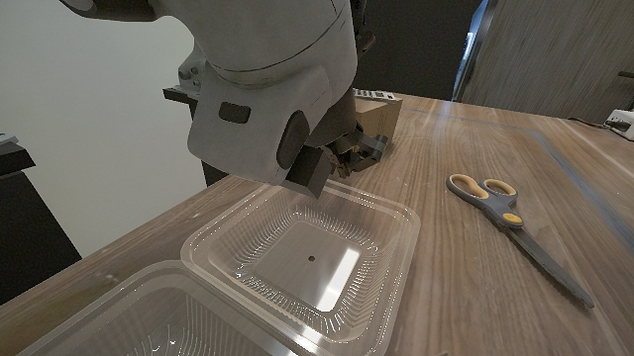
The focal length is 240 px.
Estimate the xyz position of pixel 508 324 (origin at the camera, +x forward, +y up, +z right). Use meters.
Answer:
(0.176, -0.109, 0.142)

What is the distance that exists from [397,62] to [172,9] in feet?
6.750

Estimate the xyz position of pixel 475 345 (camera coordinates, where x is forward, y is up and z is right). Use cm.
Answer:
(16.2, -11.5, 10.8)

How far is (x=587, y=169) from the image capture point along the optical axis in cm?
41.5

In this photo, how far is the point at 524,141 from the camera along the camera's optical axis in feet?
1.701

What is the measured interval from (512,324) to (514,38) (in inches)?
79.95

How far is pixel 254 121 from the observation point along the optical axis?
0.411ft

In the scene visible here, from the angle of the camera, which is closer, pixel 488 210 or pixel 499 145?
pixel 488 210

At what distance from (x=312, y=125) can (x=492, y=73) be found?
206.8cm

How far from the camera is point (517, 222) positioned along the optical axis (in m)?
0.254

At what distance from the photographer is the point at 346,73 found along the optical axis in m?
0.143

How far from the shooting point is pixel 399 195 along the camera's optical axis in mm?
313

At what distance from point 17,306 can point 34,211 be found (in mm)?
250

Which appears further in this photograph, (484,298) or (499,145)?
(499,145)

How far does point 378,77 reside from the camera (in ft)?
6.427

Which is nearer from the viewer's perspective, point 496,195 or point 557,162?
point 496,195

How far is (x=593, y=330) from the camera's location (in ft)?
0.576
